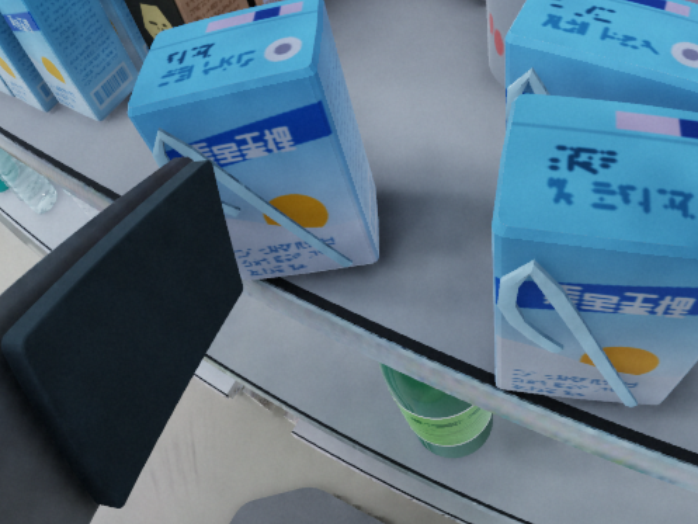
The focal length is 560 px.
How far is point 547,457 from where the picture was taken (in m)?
0.52

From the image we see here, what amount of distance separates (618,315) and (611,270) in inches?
0.70

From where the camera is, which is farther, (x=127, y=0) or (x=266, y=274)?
(x=127, y=0)

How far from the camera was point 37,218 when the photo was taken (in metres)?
0.89

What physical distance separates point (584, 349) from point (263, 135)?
0.09 metres

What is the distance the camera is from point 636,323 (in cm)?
10.4

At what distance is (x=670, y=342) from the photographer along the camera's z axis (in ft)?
0.35

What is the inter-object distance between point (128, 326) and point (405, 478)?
914 millimetres

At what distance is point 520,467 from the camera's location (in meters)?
0.52

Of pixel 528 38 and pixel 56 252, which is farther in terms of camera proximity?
pixel 528 38

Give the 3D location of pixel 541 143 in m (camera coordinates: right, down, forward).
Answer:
(0.035, -0.022, 0.097)

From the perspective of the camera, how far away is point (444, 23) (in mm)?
259

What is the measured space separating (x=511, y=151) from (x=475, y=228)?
0.318 feet

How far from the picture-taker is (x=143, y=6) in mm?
241

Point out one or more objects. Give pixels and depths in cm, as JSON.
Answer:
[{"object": "small blue drink carton", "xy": [266, 129], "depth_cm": 13.8}]

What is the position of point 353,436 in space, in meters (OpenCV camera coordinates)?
(0.000, 0.184, 0.579)

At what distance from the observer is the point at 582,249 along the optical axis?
87 millimetres

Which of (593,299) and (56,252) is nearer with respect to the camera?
(56,252)
